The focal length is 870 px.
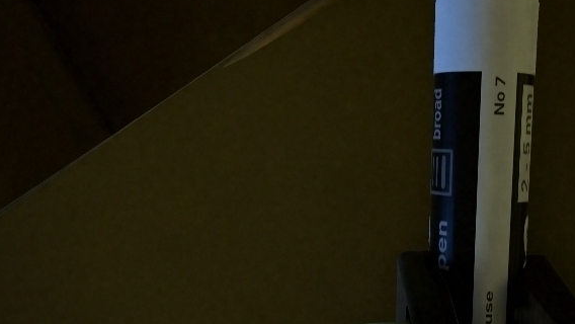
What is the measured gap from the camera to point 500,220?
152 millimetres

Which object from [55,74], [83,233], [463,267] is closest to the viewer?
[463,267]

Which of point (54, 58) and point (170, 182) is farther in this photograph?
point (54, 58)

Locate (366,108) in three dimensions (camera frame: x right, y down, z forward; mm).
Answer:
(19, -13, 214)

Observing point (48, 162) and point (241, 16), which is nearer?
point (48, 162)

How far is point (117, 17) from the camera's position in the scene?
520 millimetres

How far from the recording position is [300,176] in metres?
0.21

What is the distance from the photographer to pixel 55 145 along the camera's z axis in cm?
41.2

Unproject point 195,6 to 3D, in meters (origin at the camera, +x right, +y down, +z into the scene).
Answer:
(-0.053, -0.090, 0.509)

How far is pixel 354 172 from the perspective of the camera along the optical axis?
8.26 inches

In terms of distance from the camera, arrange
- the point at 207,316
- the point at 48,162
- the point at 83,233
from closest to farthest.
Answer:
the point at 207,316 < the point at 83,233 < the point at 48,162

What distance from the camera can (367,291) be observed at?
199 mm

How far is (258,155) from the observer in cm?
22.2

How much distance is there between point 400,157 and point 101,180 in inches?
3.30

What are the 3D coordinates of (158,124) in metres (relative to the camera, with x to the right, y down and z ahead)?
(-0.035, -0.010, 0.237)

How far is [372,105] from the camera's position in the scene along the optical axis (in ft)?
0.70

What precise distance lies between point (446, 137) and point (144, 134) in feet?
0.35

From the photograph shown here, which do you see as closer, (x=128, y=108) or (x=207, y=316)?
(x=207, y=316)

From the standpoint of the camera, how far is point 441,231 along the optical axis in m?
0.16

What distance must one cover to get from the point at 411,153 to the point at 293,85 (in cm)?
3.8

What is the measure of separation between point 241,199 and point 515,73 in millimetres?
89

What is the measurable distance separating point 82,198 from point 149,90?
279 mm

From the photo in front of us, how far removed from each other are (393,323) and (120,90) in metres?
0.40
